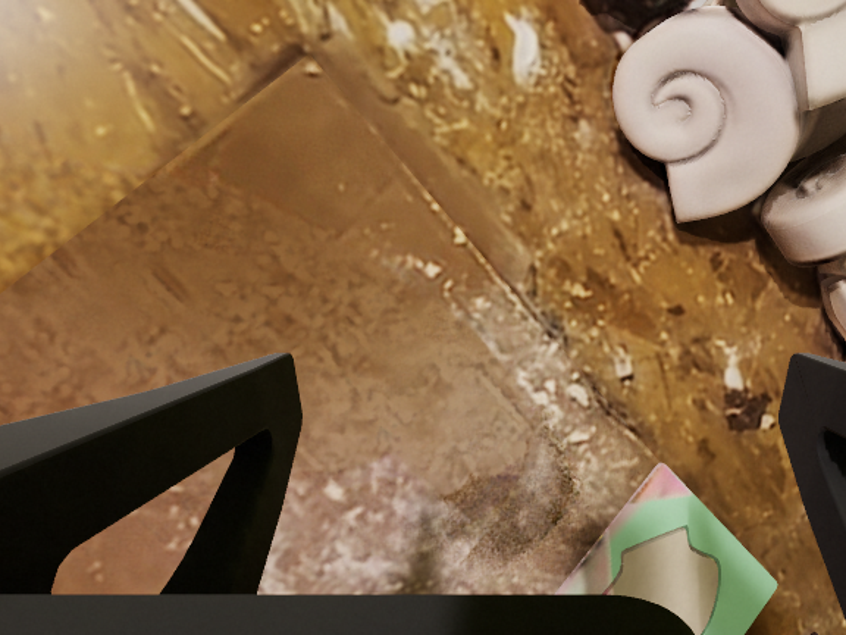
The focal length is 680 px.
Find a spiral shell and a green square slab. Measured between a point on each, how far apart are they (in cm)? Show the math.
Spiral shell: pixel (726, 88), depth ≈ 24.2 cm
Green square slab: pixel (745, 598), depth ≈ 28.1 cm
Difference across the image ≈ 19.7 cm
Depth difference = 28.1 − 24.2 = 3.9 cm
Total distance = √(difference across the image² + depth difference²) = √(19.7² + 3.9²) = 20.1 cm
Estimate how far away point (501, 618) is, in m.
0.04
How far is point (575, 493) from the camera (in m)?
0.27
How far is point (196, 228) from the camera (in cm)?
21.9
